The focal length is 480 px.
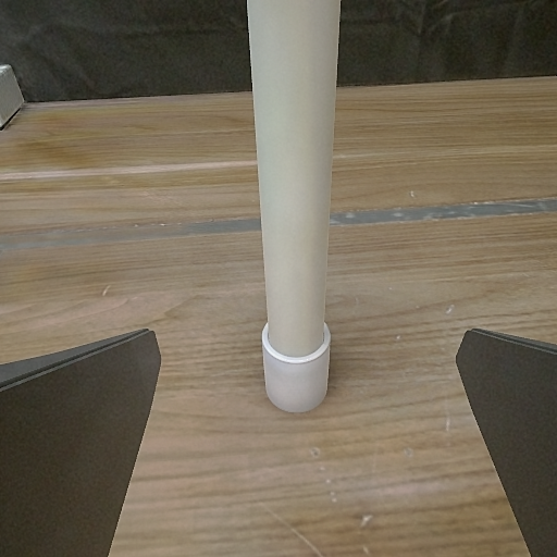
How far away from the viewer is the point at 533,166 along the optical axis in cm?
43.0

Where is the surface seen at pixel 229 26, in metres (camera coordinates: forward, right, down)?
(0.527, -0.054, -0.275)

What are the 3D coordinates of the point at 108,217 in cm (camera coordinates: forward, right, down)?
(39.1, -13.8, -5.0)

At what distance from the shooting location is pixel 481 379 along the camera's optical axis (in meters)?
0.105

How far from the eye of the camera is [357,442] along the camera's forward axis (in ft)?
0.789

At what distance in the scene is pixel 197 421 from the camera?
252 mm

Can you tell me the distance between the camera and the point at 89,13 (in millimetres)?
512

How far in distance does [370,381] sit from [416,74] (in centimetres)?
44.6

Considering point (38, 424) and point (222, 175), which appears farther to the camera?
point (222, 175)

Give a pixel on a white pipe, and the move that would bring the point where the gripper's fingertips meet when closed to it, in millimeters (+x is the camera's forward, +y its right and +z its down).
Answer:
(298, 252), offset (67, 0, -25)

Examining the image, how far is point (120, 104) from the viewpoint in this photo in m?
0.558

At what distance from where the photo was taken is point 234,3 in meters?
0.512

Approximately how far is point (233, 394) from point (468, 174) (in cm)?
29.3

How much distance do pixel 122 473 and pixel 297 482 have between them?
0.492 feet

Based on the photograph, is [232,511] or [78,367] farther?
[232,511]

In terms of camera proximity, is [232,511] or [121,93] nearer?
[232,511]

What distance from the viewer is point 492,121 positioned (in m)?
0.499

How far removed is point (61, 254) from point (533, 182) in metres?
0.387
